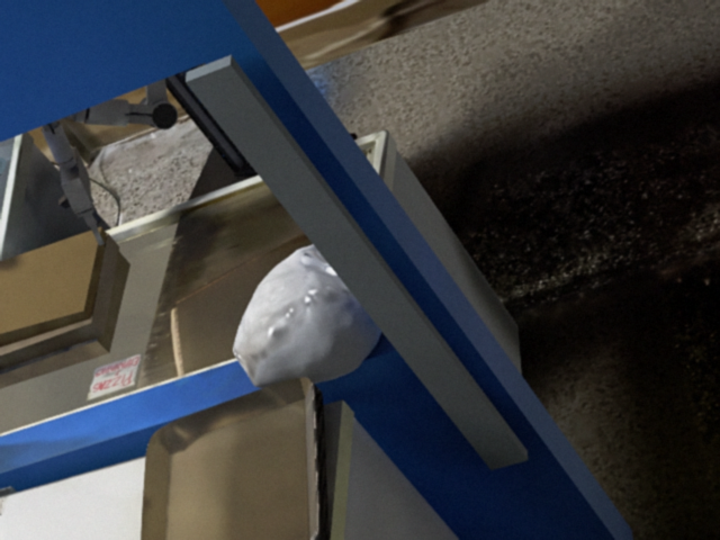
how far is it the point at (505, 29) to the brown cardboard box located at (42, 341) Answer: Just about 2.04 m.
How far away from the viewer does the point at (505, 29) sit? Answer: The point at (505, 29) sits about 5.13 m away.
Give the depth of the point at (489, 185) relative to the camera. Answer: 4.75 m.
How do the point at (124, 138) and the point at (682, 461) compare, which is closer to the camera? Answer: The point at (682, 461), by the look of it.
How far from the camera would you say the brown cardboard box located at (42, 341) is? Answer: Close to 3.70 m.
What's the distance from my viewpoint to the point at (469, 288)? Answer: Around 4.04 m.
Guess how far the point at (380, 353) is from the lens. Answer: 3.20 m from the camera.
